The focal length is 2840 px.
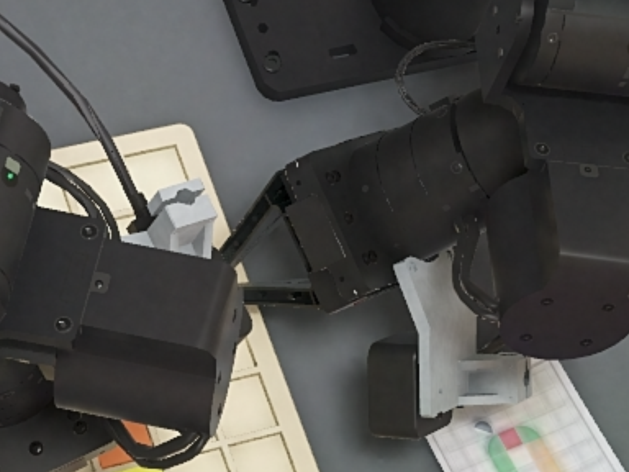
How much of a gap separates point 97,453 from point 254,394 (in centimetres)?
18.4

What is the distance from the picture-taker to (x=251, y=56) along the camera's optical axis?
4.453ft

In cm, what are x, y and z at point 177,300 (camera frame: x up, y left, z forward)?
(-2.3, 4.8, 99.6)

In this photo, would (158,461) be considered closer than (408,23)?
Yes

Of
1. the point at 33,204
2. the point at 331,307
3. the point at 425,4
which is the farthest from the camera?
the point at 425,4

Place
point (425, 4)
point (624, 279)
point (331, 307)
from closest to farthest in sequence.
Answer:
1. point (624, 279)
2. point (331, 307)
3. point (425, 4)

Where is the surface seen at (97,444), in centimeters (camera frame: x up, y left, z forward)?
(-8.2, 8.5, 110.8)

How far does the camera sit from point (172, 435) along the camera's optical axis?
126.8 cm

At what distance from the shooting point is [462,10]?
1350 millimetres

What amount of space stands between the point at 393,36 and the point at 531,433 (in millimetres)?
206

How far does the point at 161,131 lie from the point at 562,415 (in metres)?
0.23

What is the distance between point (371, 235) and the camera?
4.035 feet

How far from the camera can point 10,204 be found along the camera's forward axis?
95.9cm

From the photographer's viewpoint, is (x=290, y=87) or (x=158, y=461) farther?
(x=290, y=87)

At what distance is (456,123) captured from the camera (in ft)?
3.99

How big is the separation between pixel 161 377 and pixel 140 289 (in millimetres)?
34

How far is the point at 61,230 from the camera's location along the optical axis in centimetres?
100.8

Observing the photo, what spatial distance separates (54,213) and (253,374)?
293mm

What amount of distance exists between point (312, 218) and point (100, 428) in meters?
0.16

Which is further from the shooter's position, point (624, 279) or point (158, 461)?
point (624, 279)

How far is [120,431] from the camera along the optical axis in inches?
41.31

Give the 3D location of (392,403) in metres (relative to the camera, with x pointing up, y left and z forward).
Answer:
(-0.073, -0.034, 1.233)

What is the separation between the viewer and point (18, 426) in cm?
111.0
